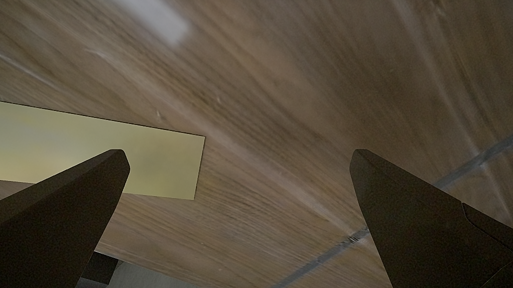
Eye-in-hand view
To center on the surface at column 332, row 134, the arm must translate right.
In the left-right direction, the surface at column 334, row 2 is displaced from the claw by 6.3 cm right.
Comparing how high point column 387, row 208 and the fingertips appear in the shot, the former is lower.
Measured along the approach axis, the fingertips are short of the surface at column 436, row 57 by 13.3 cm.
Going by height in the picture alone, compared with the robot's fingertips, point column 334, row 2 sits higher.
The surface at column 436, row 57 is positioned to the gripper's right.
